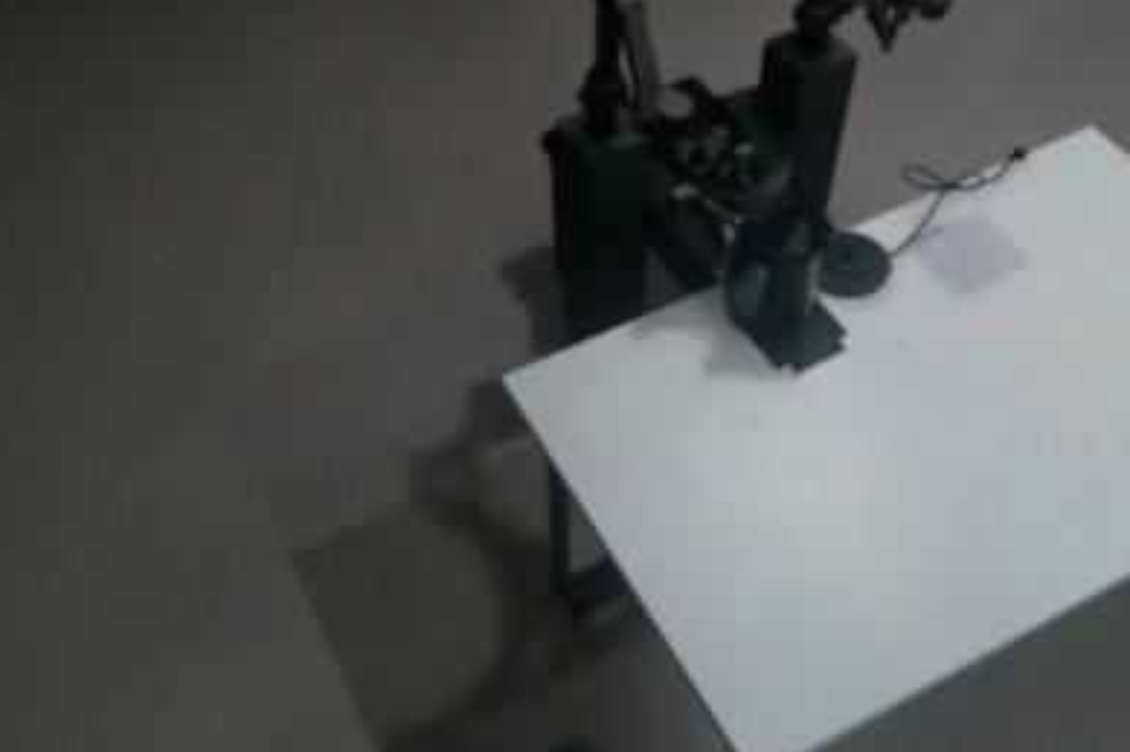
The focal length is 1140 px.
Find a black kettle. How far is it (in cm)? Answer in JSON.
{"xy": [794, 239], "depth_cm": 192.3}
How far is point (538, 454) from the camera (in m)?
2.73
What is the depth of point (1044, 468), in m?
1.76
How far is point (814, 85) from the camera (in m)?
2.37
